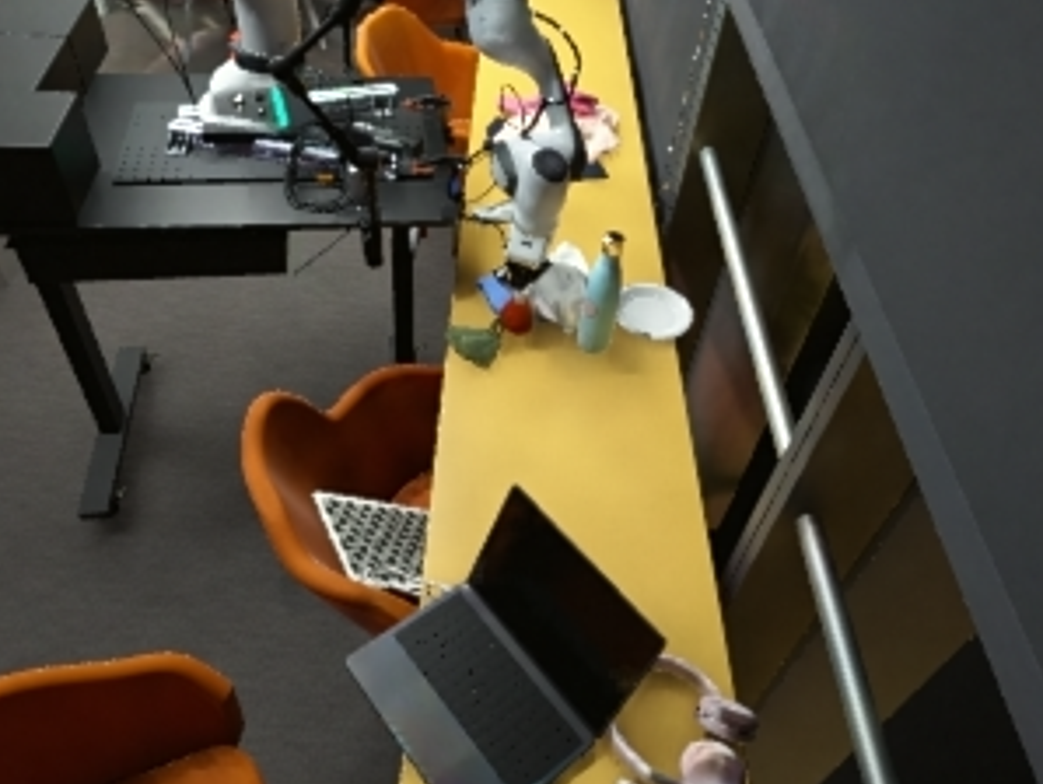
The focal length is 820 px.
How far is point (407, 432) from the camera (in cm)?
171.6
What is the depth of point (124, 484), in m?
2.18
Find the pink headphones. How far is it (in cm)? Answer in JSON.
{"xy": [719, 761], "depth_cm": 103.7}
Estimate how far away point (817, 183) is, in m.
1.08
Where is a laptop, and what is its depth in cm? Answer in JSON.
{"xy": [456, 673], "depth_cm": 113.2}
